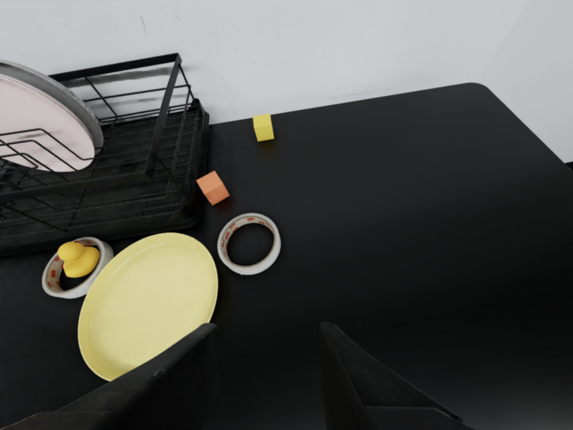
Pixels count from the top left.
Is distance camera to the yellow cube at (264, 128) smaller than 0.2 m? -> No.
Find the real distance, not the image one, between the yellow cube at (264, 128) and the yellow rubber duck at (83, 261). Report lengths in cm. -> ~36.3 cm.
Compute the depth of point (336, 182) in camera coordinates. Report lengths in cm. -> ~37.5 cm.
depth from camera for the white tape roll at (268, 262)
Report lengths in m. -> ~0.299 m.
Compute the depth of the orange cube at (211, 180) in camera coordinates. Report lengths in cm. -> ~35.8 cm.
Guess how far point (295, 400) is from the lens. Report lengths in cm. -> ~23.8 cm.
